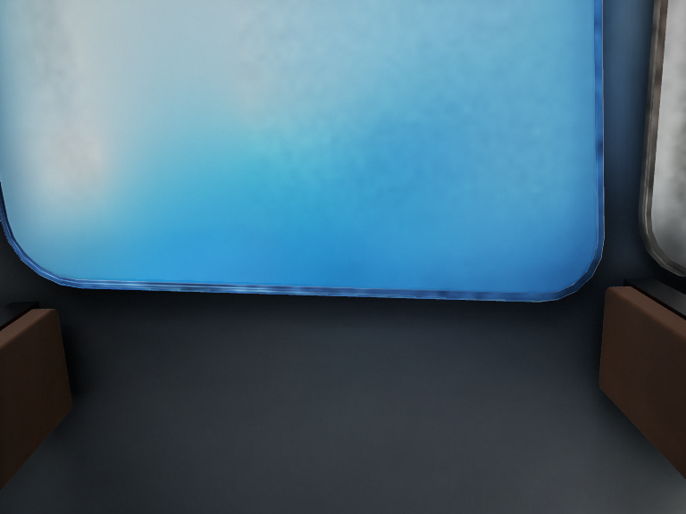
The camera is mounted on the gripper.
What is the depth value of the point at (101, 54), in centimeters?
7.4 centimeters

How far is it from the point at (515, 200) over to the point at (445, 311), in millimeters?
19 millimeters

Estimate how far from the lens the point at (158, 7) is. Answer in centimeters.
7.3 centimeters

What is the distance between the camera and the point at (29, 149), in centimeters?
7.6 centimeters

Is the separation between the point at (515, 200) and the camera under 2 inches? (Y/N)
N

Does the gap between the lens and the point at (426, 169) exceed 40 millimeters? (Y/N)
Y

